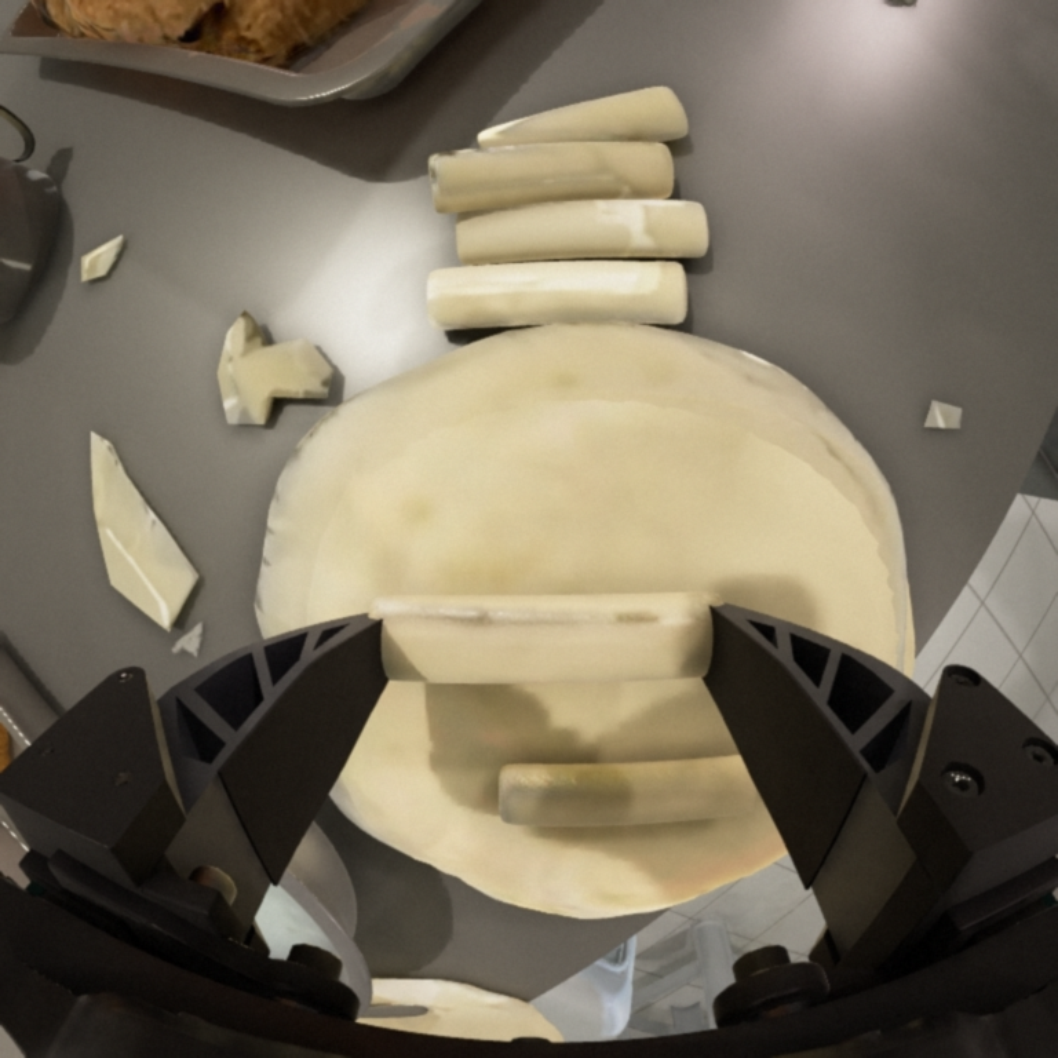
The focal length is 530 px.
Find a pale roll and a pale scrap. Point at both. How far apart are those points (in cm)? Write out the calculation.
Pale roll: at (431, 656), depth ≈ 10.9 cm
Pale scrap: at (128, 548), depth ≈ 18.3 cm
Offset in the image plane ≈ 15.4 cm
Depth offset = 18.3 - 10.9 = 7.4 cm
Distance = √(offset in the image plane² + depth offset²) = √(15.4² + 7.4²) = 17.1 cm
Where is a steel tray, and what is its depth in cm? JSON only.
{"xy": [411, 29], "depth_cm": 10.8}
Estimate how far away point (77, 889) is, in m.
0.033
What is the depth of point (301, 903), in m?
0.140
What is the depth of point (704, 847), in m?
0.157
